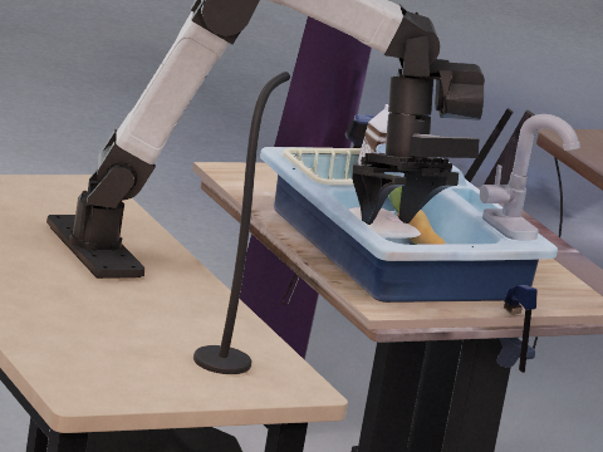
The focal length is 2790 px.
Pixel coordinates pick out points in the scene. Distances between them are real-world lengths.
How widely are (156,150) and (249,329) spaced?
0.913 feet

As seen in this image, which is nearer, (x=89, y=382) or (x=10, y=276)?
(x=89, y=382)

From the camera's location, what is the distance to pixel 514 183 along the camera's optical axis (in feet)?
12.15

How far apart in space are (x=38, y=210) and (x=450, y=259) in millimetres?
601

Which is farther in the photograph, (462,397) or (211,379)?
(462,397)

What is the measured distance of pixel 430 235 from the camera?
3.72m

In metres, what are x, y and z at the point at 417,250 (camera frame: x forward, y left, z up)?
(3.572, -0.149, -0.031)

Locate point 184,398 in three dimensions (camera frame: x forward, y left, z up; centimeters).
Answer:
(328.3, 13.8, -20.3)

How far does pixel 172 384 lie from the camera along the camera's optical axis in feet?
10.88

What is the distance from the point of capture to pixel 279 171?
3815 millimetres

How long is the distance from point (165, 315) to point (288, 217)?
37.1 cm

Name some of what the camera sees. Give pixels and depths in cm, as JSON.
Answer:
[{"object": "grey toy faucet knob", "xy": [504, 191], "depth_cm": 369.8}, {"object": "yellow dish rack", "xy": [288, 156], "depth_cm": 383.8}, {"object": "grey toy faucet spout", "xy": [565, 136], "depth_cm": 364.7}, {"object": "blue clamp", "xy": [509, 349], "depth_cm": 365.4}]

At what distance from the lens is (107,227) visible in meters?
3.66

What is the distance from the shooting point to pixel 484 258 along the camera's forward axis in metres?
3.62

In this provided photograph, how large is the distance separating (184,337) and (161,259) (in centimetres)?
27.0

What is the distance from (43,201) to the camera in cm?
385.9

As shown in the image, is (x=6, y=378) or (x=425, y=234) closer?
(x=6, y=378)

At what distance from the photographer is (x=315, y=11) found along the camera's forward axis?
140.89 inches
